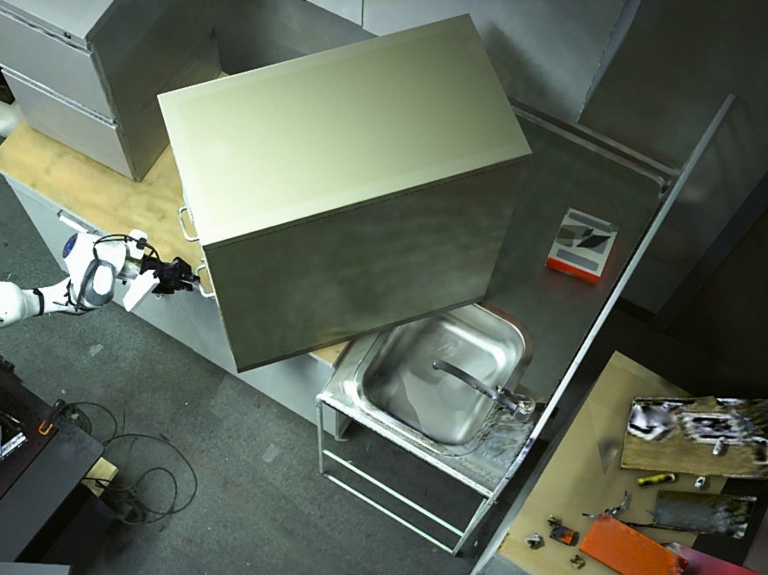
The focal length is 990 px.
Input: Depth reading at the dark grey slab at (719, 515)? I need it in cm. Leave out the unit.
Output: 254
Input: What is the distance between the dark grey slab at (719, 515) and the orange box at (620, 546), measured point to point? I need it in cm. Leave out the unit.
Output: 29
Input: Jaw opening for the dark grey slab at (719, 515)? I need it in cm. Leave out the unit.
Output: 10
